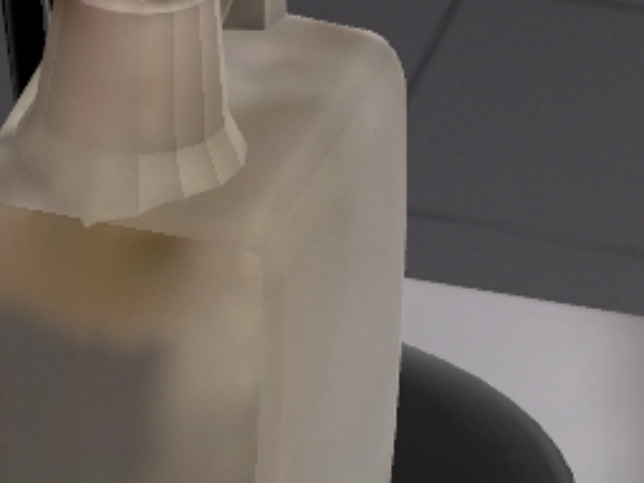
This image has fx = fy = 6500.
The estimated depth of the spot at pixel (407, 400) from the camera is 128.6cm.
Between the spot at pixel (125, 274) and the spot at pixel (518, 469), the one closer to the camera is the spot at pixel (125, 274).
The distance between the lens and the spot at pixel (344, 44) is 106.8cm.
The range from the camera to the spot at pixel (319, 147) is 104.0cm.
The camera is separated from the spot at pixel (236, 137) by 103.0cm.
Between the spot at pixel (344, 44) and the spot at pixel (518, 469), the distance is 21.5cm.
